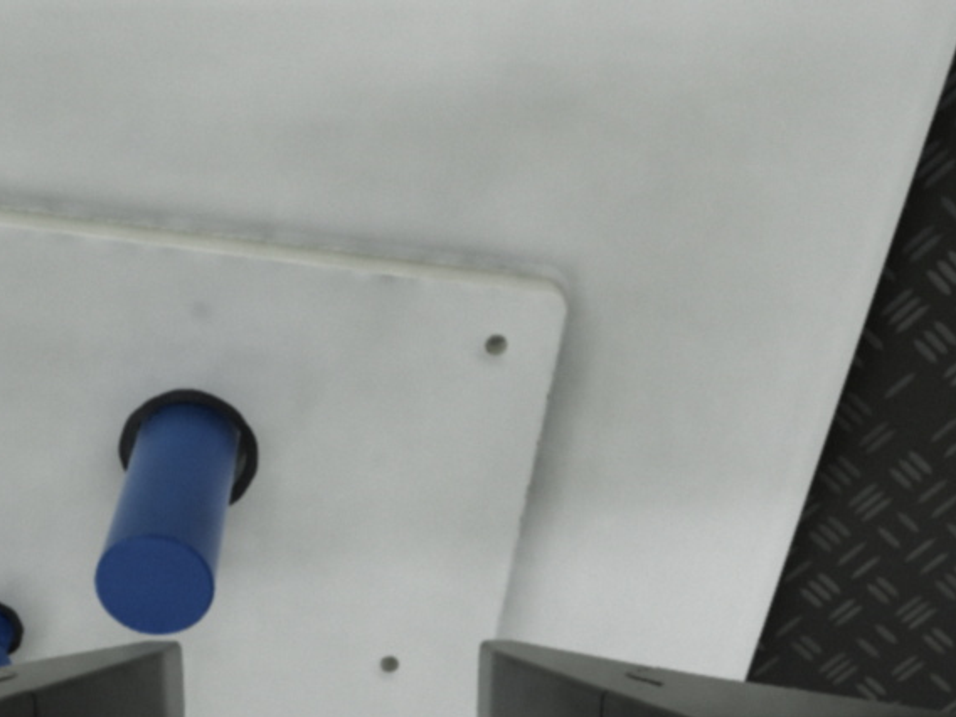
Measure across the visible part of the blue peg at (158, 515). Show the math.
Real size ≈ 1.5 cm
Endpoints: (116, 507), (225, 528)
Apparent size = √((225 - 116)² + (528 - 507)²) = 111 px
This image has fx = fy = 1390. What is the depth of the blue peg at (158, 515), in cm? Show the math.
Depth = focal length × real size / apparent size = 1390 × 1.5 / 111 = 18.8 cm
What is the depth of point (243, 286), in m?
0.207
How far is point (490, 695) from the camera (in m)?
0.147
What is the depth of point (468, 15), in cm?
19.6
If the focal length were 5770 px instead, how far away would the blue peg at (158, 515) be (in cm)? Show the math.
Depth = focal length × real size / apparent size = 5770 × 1.5 / 111 = 78.0 cm
